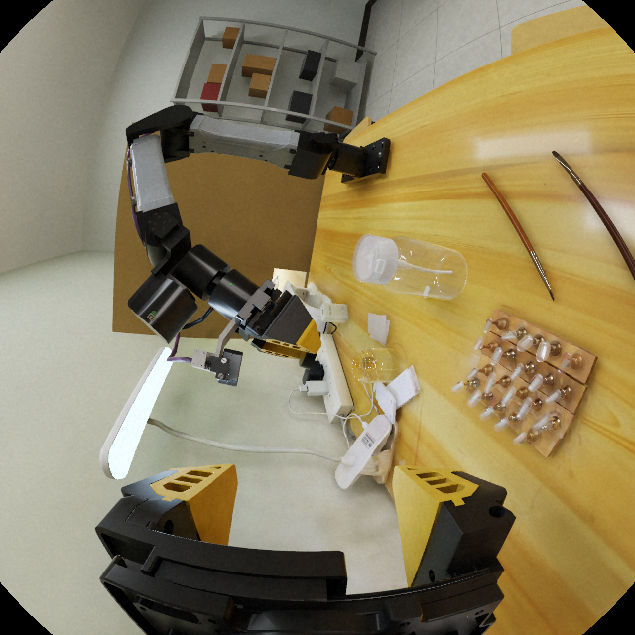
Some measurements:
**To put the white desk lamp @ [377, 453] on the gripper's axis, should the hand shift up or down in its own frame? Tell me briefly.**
Shift down.

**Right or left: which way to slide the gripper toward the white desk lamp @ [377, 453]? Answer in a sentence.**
Relative to my fingers, the white desk lamp @ [377, 453] is on my right.

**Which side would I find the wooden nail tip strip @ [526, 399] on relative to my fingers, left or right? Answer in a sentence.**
The lateral correction needed for the wooden nail tip strip @ [526, 399] is to the right.

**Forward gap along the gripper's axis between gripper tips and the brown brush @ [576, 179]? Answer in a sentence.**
The fingertips would come level with the brown brush @ [576, 179] after a forward move of 1.9 centimetres.

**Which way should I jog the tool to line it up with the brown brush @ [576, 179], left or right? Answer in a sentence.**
Relative to the end effector, the brown brush @ [576, 179] falls on the right.

